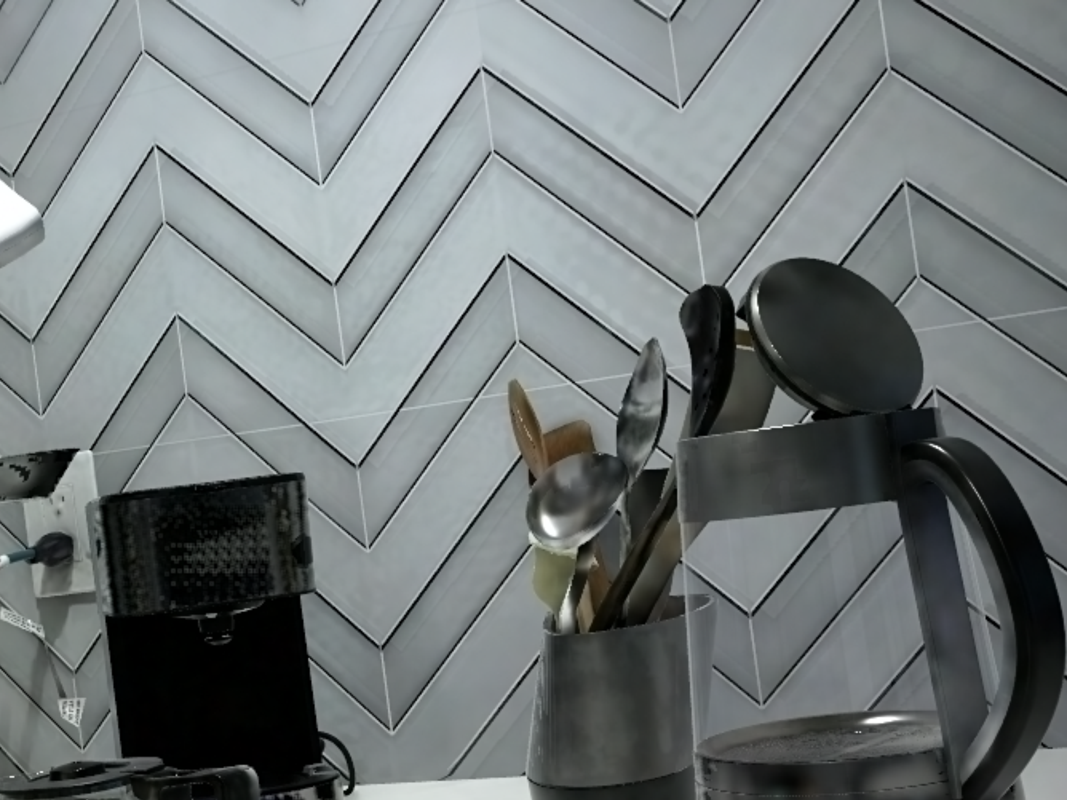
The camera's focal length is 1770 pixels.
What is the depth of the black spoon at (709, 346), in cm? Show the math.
Actual span ≈ 7.8 cm
Edges: (705, 284), (714, 422)
Span in pixels = √((714 − 705)² + (422 − 284)²) = 138 px
Distance from the camera = focal length × actual span ÷ span in pixels = 1770 × 7.8 ÷ 138 = 100.0 cm
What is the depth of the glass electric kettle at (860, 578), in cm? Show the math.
Actual span ≈ 16.8 cm
Edges: (683, 590), (1050, 567)
Span in pixels = √((1050 − 683)² + (590 − 567)²) = 368 px
Distance from the camera = focal length × actual span ÷ span in pixels = 1770 × 16.8 ÷ 368 = 80.8 cm
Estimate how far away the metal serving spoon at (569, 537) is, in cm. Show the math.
Actual span ≈ 4.2 cm
Edges: (527, 522), (595, 547)
Span in pixels = √((595 − 527)² + (547 − 522)²) = 72 px
Distance from the camera = focal length × actual span ÷ span in pixels = 1770 × 4.2 ÷ 72 = 103.2 cm
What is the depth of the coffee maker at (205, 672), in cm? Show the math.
Actual span ≈ 14.4 cm
Edges: (107, 685), (307, 660)
Span in pixels = √((307 − 107)² + (685 − 660)²) = 202 px
Distance from the camera = focal length × actual span ÷ span in pixels = 1770 × 14.4 ÷ 202 = 126.2 cm
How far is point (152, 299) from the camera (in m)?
1.517
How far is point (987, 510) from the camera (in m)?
0.759
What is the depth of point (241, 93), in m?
1.473
